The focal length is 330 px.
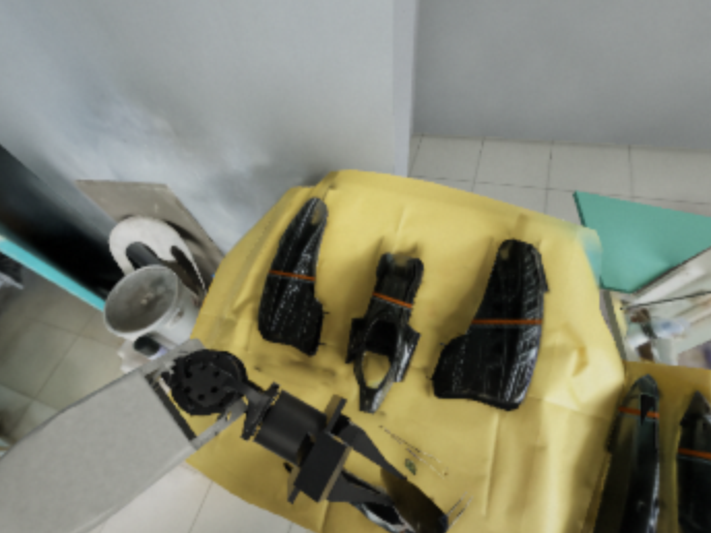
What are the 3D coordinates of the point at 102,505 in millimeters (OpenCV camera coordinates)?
(-190, 179, 200)

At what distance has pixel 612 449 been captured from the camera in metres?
0.456

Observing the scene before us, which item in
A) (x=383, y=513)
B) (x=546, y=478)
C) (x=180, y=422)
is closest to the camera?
(x=180, y=422)

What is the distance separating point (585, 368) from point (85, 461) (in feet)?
1.981

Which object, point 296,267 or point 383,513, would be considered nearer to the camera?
point 383,513

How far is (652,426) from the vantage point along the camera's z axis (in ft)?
1.483

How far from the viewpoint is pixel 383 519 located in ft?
1.285

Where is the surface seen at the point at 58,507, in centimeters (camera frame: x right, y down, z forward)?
(-21.7, 17.6, 19.2)

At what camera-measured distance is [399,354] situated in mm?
480

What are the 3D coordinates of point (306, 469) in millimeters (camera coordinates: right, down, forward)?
(-37, 150, 211)

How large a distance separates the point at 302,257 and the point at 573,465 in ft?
1.671

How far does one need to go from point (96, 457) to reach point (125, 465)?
0.022 metres

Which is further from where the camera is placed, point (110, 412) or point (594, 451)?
point (594, 451)

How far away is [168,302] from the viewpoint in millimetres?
1003

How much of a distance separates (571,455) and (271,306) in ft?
1.642

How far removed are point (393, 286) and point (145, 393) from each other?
36.4 cm

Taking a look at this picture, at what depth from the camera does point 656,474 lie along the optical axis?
0.417m

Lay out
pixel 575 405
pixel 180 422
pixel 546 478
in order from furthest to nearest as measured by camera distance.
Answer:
pixel 575 405, pixel 546 478, pixel 180 422

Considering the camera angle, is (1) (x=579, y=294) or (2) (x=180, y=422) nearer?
(2) (x=180, y=422)

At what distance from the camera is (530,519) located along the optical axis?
406mm

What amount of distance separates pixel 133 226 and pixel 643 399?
1309mm

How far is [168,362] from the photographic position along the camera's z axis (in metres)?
0.269

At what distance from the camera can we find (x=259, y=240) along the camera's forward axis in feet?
2.122
